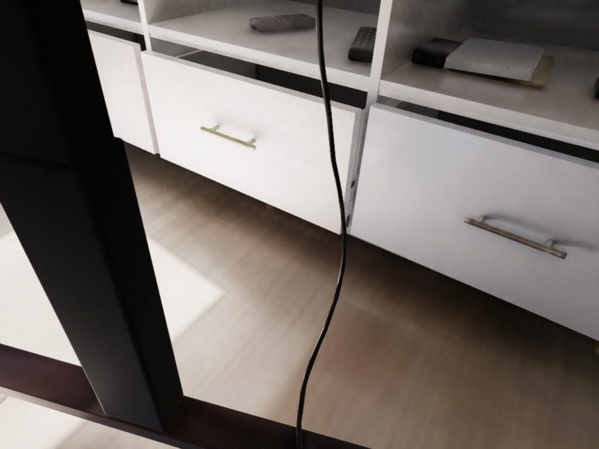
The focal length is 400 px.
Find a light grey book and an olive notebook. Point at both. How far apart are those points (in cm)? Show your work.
Light grey book: pixel (496, 61), depth: about 64.3 cm
Olive notebook: pixel (539, 78), depth: about 63.4 cm
Gap across the image: about 7.0 cm
Depth gap = 64.3 - 63.4 = 0.9 cm
Distance = sqrt(gap across the image^2 + depth gap^2) = sqrt(7.0^2 + 0.9^2) = 7.1 cm
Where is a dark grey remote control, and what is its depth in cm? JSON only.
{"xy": [309, 23], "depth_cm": 86.4}
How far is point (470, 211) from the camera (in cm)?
62.9
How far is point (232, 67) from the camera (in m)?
1.08
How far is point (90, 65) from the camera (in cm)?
26.1
